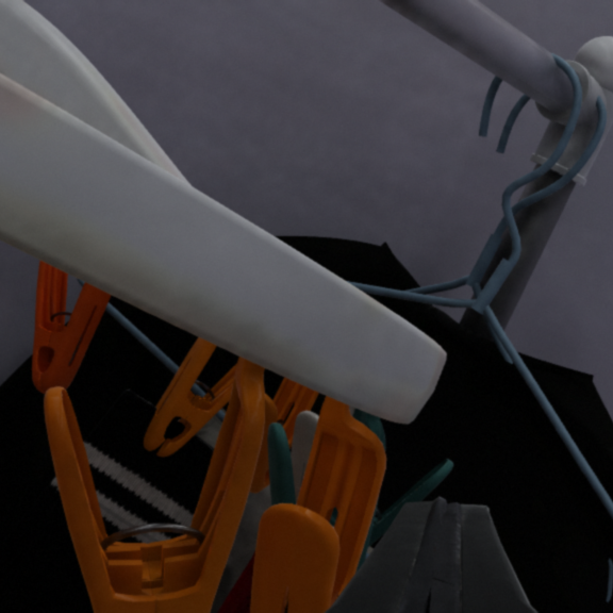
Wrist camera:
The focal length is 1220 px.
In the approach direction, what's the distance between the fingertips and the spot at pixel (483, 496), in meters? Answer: 0.206 m
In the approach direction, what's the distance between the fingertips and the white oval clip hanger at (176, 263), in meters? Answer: 0.024 m
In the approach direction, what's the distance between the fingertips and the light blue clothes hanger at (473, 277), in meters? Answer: 0.296 m
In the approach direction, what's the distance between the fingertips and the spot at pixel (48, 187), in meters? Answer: 0.022 m
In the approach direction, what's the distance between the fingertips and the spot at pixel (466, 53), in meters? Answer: 0.308 m
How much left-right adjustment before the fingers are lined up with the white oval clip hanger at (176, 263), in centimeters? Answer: left 3.3 cm
